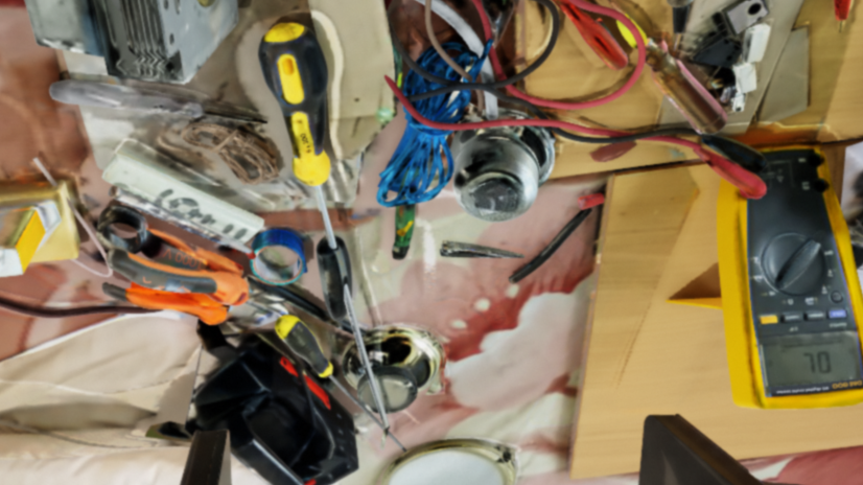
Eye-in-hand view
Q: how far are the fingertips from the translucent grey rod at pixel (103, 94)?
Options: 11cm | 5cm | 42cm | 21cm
42cm
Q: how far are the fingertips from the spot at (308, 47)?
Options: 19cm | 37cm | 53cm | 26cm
37cm
